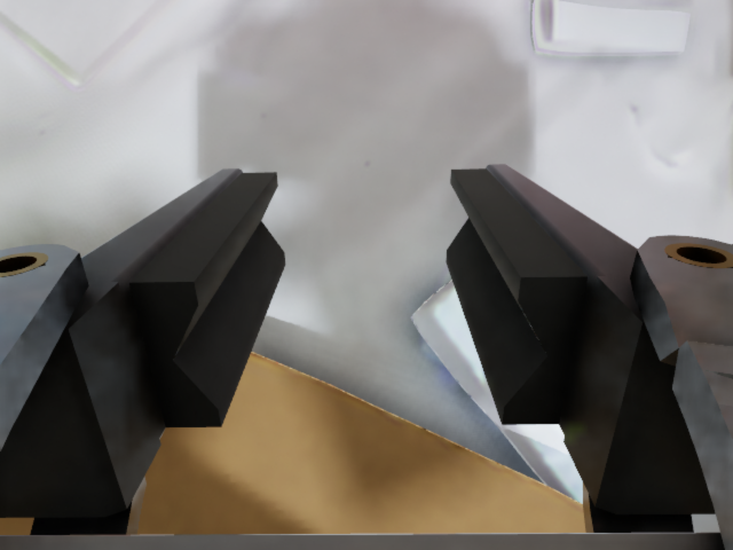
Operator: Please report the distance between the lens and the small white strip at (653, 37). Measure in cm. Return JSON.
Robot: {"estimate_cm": 17.5}
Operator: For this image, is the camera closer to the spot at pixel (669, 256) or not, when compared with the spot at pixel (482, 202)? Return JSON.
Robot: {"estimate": true}
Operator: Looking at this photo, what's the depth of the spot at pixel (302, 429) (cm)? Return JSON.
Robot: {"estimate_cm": 14.4}
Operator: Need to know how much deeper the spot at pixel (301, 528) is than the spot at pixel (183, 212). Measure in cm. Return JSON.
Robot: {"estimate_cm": 6.3}
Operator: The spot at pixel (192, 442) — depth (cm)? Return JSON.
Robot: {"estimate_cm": 14.6}
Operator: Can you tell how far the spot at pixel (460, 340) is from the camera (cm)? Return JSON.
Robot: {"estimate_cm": 15.7}
